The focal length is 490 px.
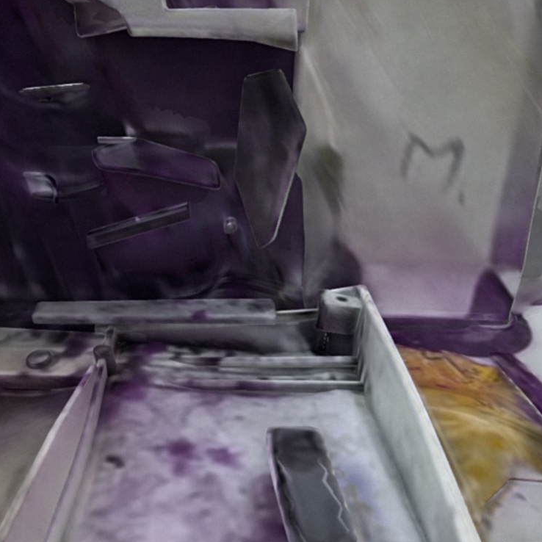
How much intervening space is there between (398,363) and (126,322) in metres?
0.076

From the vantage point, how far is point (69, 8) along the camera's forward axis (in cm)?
13.4

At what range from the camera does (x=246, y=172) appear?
15.1 centimetres

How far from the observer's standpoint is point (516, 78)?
15.7 centimetres

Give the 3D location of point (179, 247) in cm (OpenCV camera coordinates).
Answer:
(-3.1, -0.8, 16.4)

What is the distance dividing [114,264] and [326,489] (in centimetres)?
10.1

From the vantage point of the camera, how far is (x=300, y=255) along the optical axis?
0.170 m

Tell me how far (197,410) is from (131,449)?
0.021m

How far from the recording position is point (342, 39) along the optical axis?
14.5cm

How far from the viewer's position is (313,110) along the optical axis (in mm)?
154

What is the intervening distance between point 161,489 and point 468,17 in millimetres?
153

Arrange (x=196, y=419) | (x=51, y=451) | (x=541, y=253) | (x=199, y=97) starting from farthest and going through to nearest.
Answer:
(x=541, y=253) → (x=199, y=97) → (x=196, y=419) → (x=51, y=451)

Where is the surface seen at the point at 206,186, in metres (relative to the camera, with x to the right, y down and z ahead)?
(-0.020, -0.027, 0.151)

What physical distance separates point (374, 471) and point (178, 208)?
0.288 ft

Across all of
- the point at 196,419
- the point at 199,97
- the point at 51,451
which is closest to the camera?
the point at 51,451

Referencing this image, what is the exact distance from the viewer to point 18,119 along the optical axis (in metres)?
0.144

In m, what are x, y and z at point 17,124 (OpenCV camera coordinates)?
(-0.080, -0.046, 0.145)

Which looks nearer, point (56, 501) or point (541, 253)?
point (56, 501)

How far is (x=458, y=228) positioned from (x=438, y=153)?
2.9cm

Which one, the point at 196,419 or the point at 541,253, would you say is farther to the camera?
the point at 541,253

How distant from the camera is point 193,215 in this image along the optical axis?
0.160m

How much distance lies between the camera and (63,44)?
0.139 meters

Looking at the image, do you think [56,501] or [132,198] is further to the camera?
[132,198]
